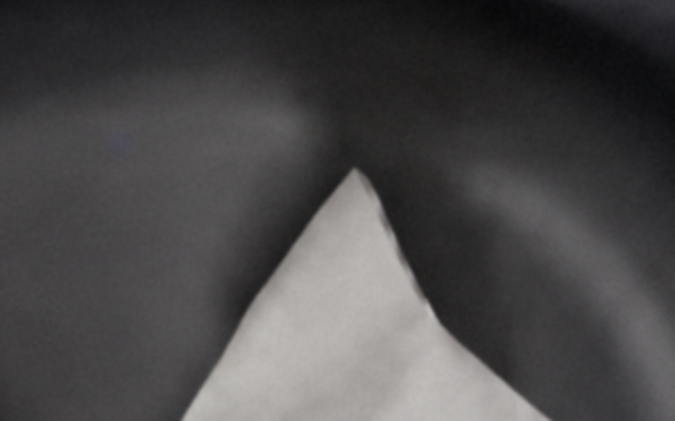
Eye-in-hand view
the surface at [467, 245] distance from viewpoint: 16.3 centimetres
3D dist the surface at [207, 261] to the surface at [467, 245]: 4.5 centimetres
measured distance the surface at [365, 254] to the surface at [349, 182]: 1.2 centimetres
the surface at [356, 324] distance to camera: 12.1 centimetres
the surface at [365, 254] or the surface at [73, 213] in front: the surface at [365, 254]
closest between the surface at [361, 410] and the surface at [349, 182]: the surface at [361, 410]
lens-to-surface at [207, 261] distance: 15.9 centimetres
